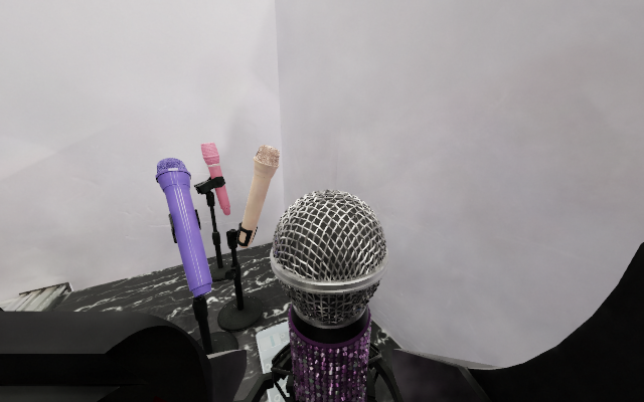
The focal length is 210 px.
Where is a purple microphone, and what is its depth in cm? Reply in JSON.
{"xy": [196, 265], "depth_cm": 30.1}
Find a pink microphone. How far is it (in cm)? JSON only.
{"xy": [211, 153], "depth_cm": 60.6}
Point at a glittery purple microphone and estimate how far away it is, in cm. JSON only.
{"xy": [323, 235], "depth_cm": 6.9}
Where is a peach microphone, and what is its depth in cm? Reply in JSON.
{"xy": [266, 171], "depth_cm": 39.3}
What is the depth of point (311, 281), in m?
0.07
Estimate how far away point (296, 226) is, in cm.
7.6
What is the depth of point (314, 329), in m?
0.08
